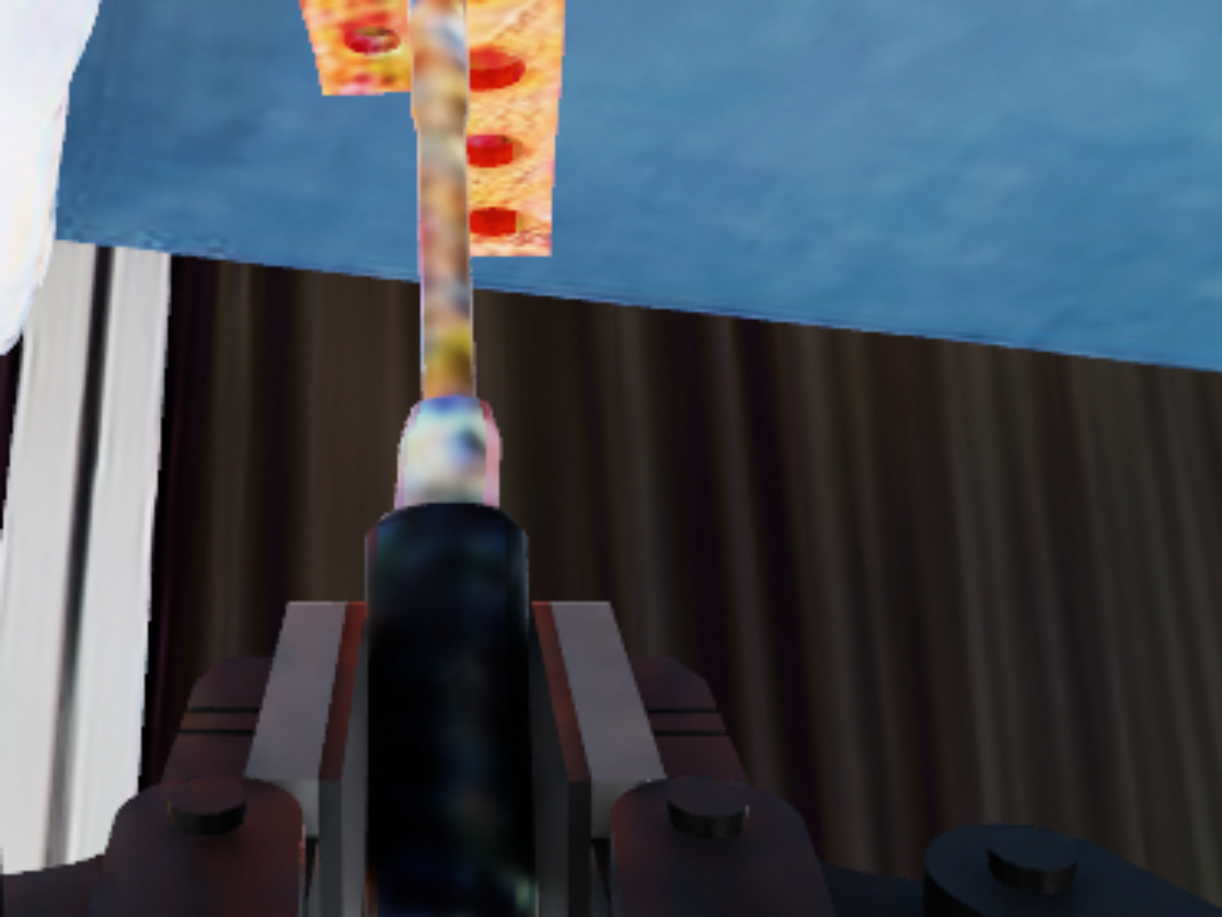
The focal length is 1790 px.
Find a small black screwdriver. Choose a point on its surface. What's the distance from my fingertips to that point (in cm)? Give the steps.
Where the fingertips would meet: at (449, 742), depth: about 15.1 cm
Small black screwdriver: at (428, 902), depth: about 14.4 cm
Forward = object depth - fingertip depth = 14.4 - 15.1 = -0.7 cm
Right of the fingertips: about -0.2 cm
Down from the fingertips: about 1.1 cm
Distance = sqrt(forward^2 + right^2 + down^2) = sqrt((-0.7)^2 + (-0.2)^2 + 1.1^2) = 1.3 cm
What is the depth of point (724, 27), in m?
0.416
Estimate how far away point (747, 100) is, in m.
0.445
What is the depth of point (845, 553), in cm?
68.3
